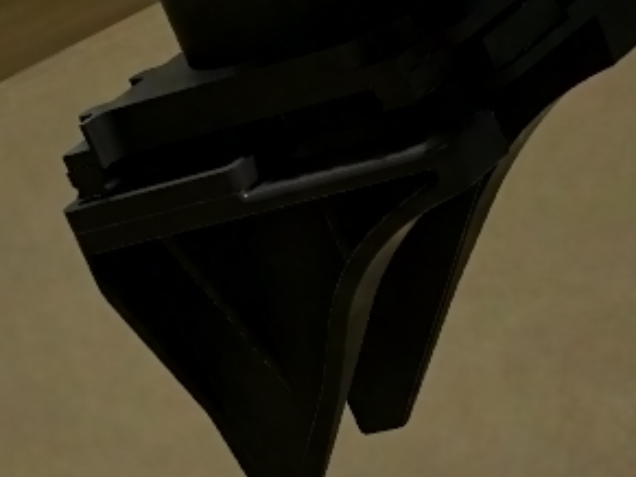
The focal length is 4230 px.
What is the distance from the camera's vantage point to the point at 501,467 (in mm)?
1152

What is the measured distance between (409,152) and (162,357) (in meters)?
0.095

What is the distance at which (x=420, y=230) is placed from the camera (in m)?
0.924

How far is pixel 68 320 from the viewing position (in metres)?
1.177

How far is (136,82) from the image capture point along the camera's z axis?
900mm

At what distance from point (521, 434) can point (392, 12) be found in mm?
329

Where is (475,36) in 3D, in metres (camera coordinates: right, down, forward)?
(0.032, -0.041, 0.852)

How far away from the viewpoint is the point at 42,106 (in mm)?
1240

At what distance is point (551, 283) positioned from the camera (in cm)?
120.5

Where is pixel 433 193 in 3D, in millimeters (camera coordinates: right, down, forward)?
(23, -9, 835)

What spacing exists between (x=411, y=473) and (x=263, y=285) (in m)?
0.263

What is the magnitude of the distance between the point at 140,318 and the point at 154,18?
1.256 ft

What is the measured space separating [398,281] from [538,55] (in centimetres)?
9.1

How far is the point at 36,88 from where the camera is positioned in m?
1.245

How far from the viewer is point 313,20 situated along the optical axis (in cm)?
86.0

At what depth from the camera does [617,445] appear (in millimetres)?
1162

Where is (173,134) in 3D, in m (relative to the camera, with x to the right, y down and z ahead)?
(-0.030, -0.021, 0.873)
